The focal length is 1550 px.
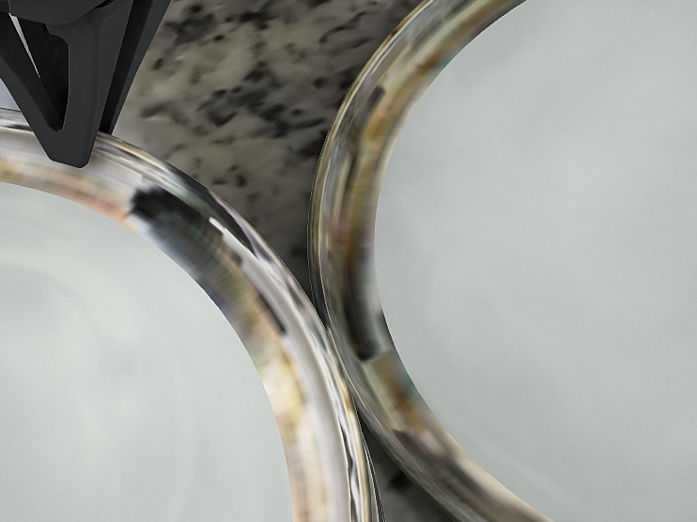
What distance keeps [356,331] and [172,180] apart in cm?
8.8

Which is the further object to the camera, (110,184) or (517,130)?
(517,130)

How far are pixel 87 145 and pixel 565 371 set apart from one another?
0.178 meters

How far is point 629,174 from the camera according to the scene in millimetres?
578

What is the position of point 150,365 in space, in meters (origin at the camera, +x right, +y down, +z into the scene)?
(-0.062, 0.033, 0.488)

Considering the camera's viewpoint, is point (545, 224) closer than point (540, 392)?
No

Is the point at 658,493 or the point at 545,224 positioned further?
the point at 545,224

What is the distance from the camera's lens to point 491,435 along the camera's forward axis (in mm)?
518

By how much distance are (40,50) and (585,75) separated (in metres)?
0.216

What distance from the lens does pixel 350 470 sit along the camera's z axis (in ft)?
1.468

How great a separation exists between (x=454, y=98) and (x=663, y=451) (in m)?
0.178

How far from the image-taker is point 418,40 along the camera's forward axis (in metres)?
0.630

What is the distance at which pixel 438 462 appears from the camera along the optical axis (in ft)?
1.687

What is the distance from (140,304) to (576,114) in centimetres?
19.7

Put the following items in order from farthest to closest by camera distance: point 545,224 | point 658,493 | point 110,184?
point 545,224 → point 110,184 → point 658,493

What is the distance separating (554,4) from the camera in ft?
2.097

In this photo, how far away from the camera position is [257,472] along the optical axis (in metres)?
0.462

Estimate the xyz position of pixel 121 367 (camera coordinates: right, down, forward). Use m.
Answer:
(-0.071, 0.034, 0.489)

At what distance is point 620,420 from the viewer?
1.686 feet

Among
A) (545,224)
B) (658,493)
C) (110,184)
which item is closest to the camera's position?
(658,493)

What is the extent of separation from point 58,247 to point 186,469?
0.324ft

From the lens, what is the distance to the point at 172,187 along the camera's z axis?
0.515 meters

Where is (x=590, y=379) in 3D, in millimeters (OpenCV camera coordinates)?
(81, 40, 525)
